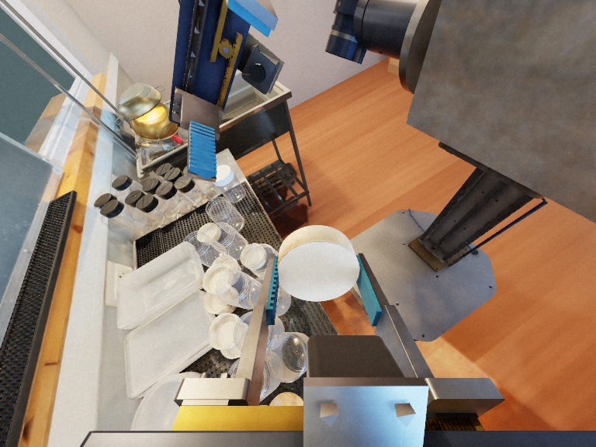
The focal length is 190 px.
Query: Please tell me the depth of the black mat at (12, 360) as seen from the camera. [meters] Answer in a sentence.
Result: Seen from the camera, the black mat at (12, 360) lies at a depth of 0.289 meters.
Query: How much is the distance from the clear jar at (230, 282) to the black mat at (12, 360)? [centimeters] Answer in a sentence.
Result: The estimated distance from the black mat at (12, 360) to the clear jar at (230, 282) is 32.8 centimeters.
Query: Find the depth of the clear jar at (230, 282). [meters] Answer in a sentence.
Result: The camera is separated from the clear jar at (230, 282) by 0.392 meters.
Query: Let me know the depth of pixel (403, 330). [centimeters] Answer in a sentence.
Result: In this image, the depth of pixel (403, 330) is roughly 9.1 centimeters.
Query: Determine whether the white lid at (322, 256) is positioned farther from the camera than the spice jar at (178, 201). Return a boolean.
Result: false
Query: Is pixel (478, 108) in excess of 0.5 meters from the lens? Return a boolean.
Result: false
